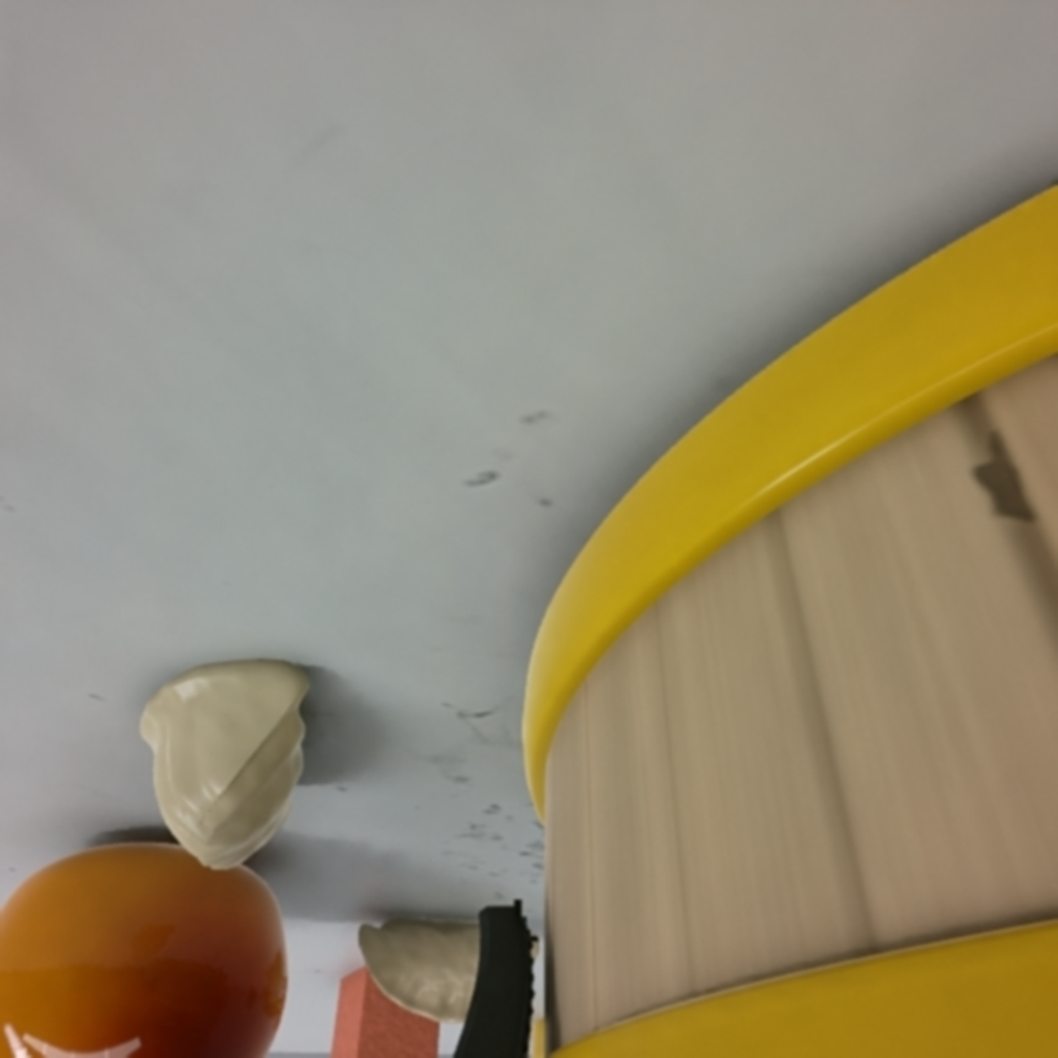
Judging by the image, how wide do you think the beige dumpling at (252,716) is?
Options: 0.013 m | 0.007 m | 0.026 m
0.026 m

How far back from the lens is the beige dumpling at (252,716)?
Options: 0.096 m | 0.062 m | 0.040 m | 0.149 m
0.149 m

